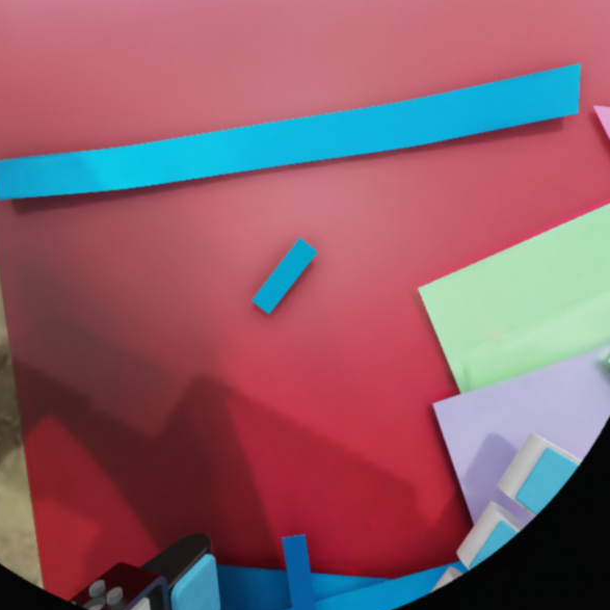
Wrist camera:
Prompt: What is the depth value of the blue paper strip @ (293, 144)?
Response: about 0.152 meters

Prompt: What distance is the surface at (370, 154) from the camera at?
Response: about 0.158 meters

Prompt: Between the blue paper strip @ (293, 144) and the green paper sheet @ (524, 332), what's the distance?
Response: about 0.138 meters

Prompt: If I'm looking through this camera, how far away is the surface at (55, 314)?
Response: about 0.147 meters

Prompt: What depth does the camera see the surface at (105, 443) at?
Response: about 0.147 meters

Prompt: does the camera sit more than 0.21 meters from the green paper sheet @ (524, 332)
Write 1 for yes and 0 for no.
Response: 0

Prompt: What's the straight distance from the surface at (370, 154) over to the surface at (328, 122)?
Response: about 0.024 meters

